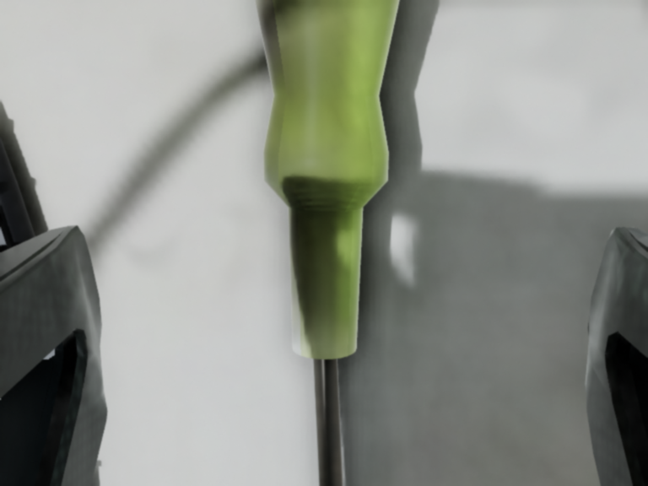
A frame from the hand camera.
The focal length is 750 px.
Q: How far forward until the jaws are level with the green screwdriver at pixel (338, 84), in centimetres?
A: 5.0 cm
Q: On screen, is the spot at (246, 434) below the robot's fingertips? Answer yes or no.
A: Yes
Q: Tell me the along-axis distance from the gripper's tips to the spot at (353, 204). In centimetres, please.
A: 4.4 cm
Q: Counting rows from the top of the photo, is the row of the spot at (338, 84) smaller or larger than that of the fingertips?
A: Smaller
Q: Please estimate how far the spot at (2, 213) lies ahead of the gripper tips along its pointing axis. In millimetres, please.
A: 53 mm
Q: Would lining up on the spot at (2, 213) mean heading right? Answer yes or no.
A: No
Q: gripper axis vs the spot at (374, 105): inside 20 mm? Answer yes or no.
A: Yes
